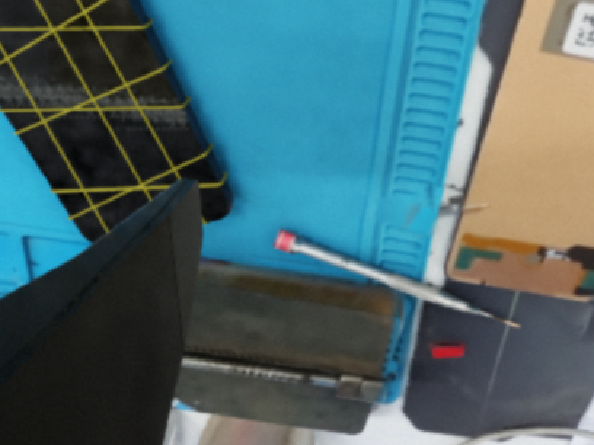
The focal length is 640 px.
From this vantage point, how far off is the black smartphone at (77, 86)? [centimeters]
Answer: Estimated at 27 cm.
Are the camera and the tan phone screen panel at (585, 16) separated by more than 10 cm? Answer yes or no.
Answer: yes
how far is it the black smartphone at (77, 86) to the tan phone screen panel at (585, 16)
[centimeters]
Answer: They're about 20 cm apart.
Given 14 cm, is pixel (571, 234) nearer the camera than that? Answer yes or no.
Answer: no
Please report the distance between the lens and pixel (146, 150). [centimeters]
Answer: 29 cm.
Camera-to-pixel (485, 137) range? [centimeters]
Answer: Roughly 26 cm from the viewpoint.
